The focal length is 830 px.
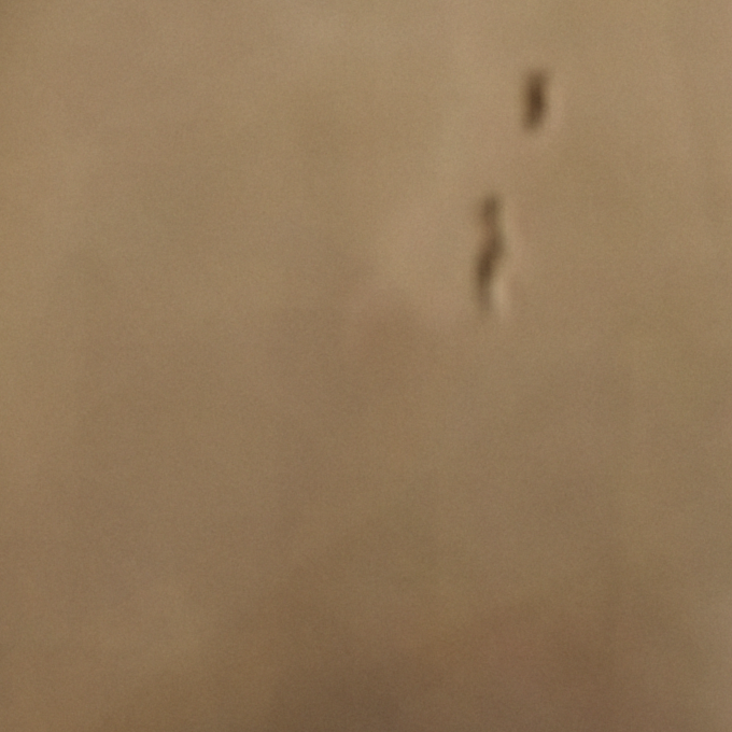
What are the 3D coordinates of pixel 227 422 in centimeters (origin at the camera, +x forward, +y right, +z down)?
(6.1, -1.0, 0.4)

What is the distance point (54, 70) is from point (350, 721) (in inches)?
2.09

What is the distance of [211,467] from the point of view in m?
0.062

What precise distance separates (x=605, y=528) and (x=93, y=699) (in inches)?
1.59

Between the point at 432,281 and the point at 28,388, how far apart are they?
0.102ft

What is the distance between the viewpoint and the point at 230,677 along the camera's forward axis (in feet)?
0.208

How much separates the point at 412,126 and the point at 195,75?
0.016 metres

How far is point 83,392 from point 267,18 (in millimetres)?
31

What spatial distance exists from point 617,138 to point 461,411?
2.3 cm

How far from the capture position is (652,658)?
0.063 m

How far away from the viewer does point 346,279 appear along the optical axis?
60mm

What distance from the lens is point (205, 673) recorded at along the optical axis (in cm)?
6.3

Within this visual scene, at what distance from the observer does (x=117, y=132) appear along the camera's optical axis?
59 millimetres

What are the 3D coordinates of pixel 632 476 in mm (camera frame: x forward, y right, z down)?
(62, 20, 8)

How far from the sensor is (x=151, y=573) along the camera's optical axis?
63mm

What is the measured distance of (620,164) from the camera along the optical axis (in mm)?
60

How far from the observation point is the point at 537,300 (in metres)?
0.061

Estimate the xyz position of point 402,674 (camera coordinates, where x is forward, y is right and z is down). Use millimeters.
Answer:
(63, 3, 23)
